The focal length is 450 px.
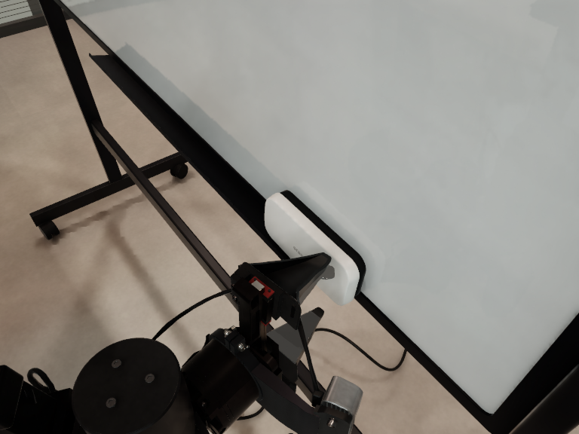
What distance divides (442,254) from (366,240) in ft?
0.28

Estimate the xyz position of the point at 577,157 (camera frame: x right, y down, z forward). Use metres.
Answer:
(0.135, -0.028, 0.213)

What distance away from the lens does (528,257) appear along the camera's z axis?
262mm

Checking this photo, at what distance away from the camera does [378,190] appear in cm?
34.9

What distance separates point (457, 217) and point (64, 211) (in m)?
1.36

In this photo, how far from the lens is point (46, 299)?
124.2 centimetres

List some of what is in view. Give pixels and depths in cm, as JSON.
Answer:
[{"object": "white block", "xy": [287, 228], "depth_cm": 45.7}]

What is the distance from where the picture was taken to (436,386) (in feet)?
3.51

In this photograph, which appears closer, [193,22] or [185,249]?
[193,22]

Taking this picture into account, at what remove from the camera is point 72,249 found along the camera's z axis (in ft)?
4.49

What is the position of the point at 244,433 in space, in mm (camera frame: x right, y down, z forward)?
(-98, 474, 994)

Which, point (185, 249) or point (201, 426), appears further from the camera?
point (185, 249)

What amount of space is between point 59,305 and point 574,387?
1.26 meters

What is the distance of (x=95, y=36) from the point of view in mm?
835

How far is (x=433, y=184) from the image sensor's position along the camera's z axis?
0.30m

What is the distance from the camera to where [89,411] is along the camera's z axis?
254 mm

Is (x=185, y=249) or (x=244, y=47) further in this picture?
(x=185, y=249)

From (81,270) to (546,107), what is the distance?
4.368ft
